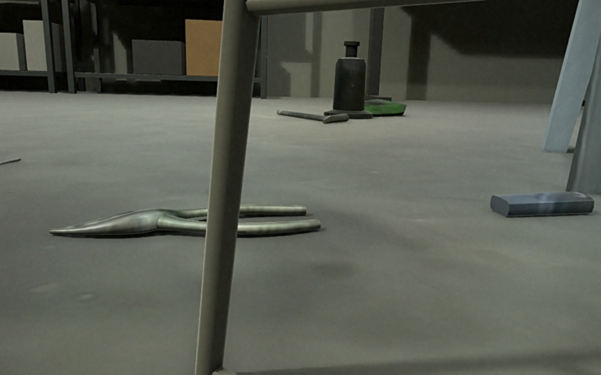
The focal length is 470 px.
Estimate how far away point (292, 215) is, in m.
0.36
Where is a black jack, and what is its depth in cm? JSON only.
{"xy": [353, 86], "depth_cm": 131.3}
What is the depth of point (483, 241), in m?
0.31
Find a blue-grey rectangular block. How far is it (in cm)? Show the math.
Location: (516, 205)
Edges: (490, 205), (594, 201)
Apparent size = √((594 - 490)² + (205 - 201)²) = 104 px
Real size ≈ 8.4 cm
Depth = focal length × real size / apparent size = 470 × 8.4 / 104 = 38.0 cm
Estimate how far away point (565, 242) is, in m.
0.32
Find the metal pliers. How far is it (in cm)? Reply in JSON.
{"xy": [161, 221], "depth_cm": 30.4}
